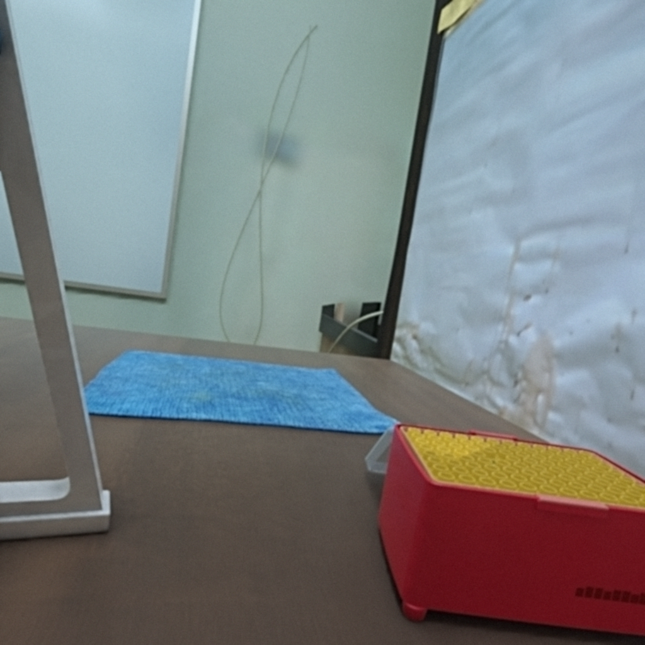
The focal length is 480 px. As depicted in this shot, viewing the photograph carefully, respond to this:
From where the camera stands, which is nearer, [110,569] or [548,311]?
[110,569]

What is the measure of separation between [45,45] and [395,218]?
1.29m

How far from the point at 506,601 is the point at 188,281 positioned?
1.62m

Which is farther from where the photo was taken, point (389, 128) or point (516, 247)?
point (389, 128)

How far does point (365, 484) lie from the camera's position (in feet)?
1.11

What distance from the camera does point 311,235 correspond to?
177.3 cm

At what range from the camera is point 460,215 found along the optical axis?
0.81 m

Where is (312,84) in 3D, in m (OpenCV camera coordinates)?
(-0.035, -0.851, 1.714)

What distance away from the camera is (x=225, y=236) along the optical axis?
1.71 metres

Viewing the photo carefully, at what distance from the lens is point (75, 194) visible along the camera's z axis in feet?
5.18

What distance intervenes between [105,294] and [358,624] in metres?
1.65

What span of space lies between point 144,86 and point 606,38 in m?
1.47

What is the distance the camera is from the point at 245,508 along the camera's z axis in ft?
0.91

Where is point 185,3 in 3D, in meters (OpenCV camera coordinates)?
(-0.454, -1.057, 1.587)

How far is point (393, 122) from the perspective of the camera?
1.79 metres

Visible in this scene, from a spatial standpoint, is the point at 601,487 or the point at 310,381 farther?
the point at 310,381

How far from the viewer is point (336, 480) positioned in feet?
1.10
